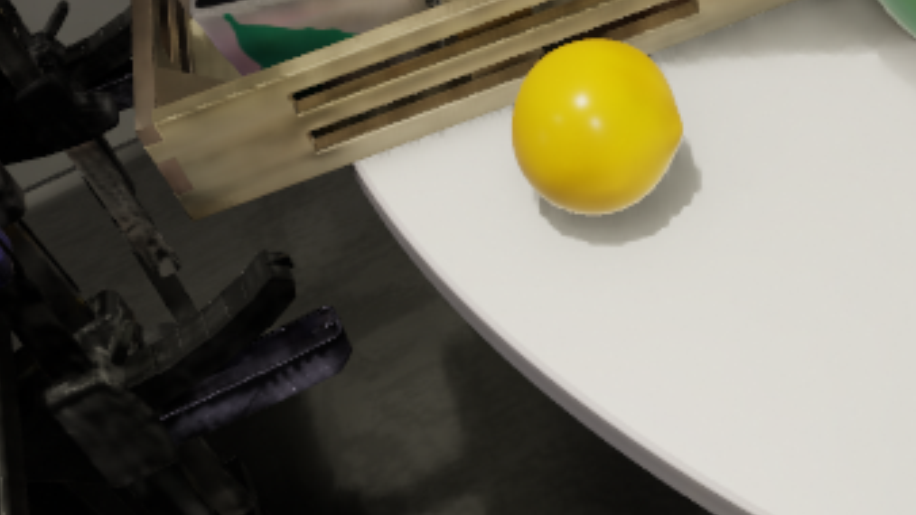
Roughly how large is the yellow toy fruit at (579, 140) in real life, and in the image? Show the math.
Real span ≈ 5.8 cm
Endpoints: (533, 187), (655, 65)
Apparent span = sqrt((655 - 533)^2 + (187 - 65)^2) = 173 px
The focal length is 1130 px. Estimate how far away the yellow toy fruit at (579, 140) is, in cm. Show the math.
Depth = focal length * real span / apparent span = 1130 * 5.8 / 173 = 37.9 cm
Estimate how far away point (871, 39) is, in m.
0.43
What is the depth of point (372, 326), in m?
1.34
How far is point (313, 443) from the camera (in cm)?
124.6
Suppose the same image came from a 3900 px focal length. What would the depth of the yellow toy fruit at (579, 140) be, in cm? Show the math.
Depth = focal length * real span / apparent span = 3900 * 5.8 / 173 = 130.8 cm
